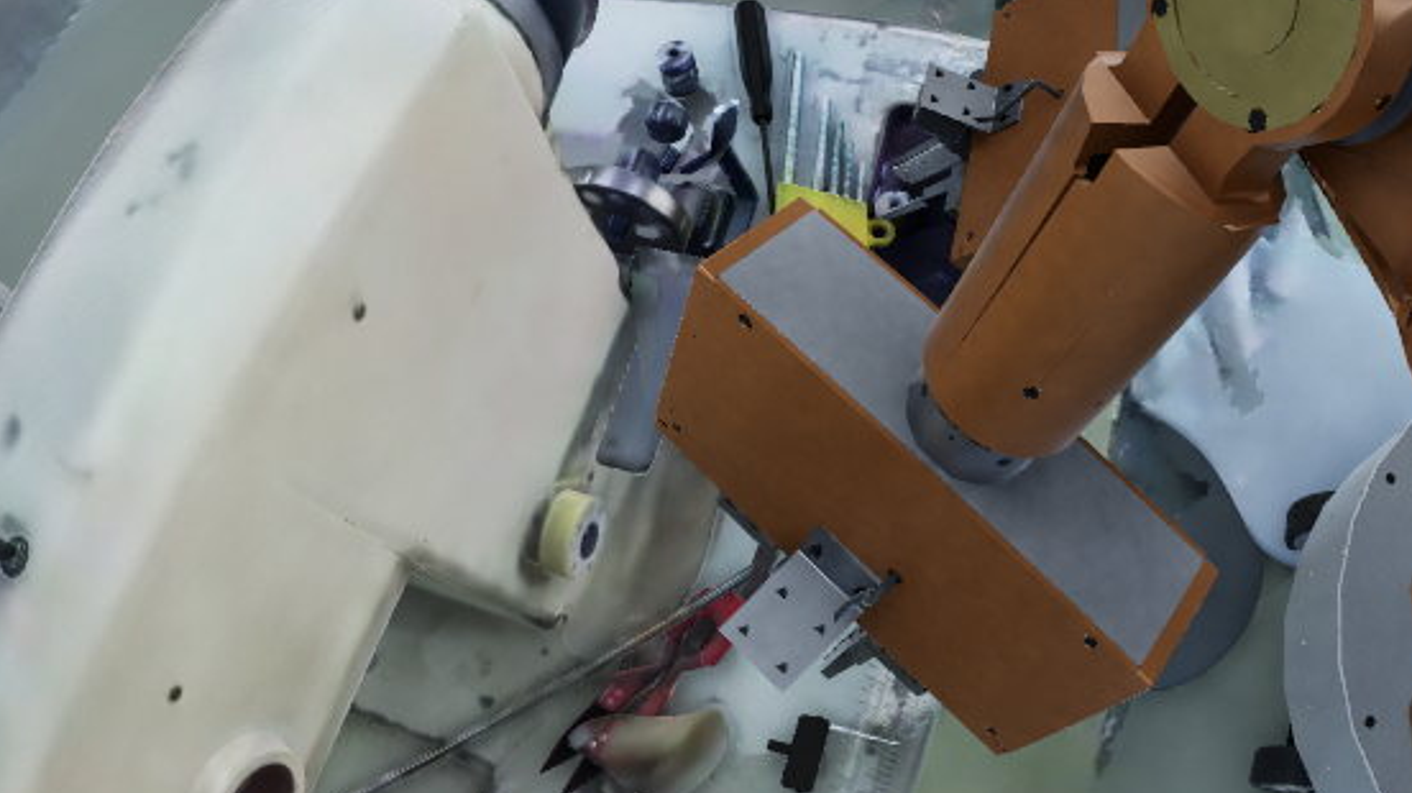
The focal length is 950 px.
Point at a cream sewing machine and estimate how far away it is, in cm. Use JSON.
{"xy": [221, 428], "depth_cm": 21.8}
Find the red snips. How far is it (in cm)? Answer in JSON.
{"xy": [707, 625], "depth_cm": 40.8}
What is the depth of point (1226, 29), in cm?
12.6
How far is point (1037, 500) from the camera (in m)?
0.221
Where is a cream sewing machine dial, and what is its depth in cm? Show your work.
Pixel: (576, 518)
Edge pixels: (550, 575), (574, 491)
Size in the image = √((574 − 550)² + (575 − 491)²) = 87 px
True size ≈ 3.6 cm
Distance from the camera = focal length × true size ÷ size in the image = 950 × 3.6 ÷ 87 = 39.3 cm
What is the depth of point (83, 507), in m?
0.199
